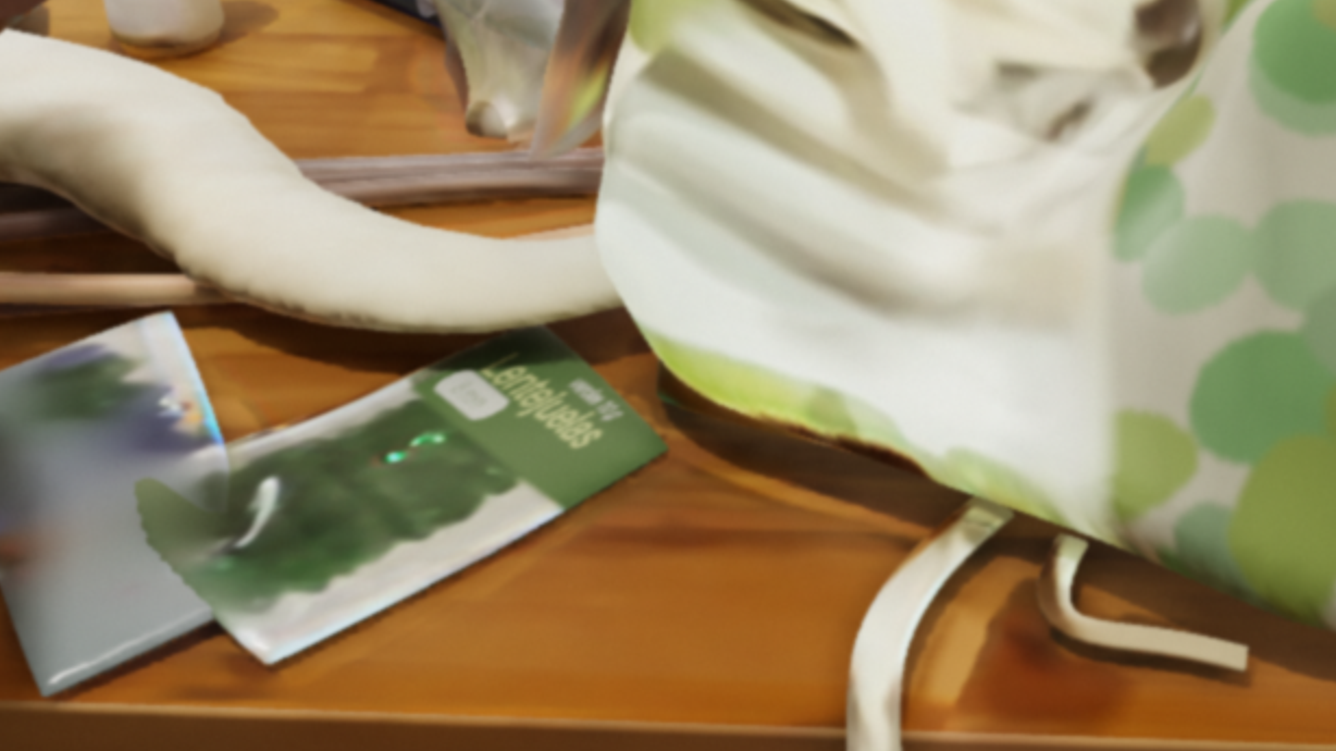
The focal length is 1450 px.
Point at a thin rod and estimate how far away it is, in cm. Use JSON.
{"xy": [127, 290], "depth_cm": 45.5}
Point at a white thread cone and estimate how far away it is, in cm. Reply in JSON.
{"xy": [162, 14], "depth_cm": 60.8}
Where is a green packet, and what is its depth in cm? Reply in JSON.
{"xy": [466, 434], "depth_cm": 41.6}
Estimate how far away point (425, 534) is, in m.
0.382
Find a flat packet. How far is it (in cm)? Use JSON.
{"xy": [151, 388], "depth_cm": 42.8}
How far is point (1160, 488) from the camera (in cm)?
34.9
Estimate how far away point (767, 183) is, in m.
0.394
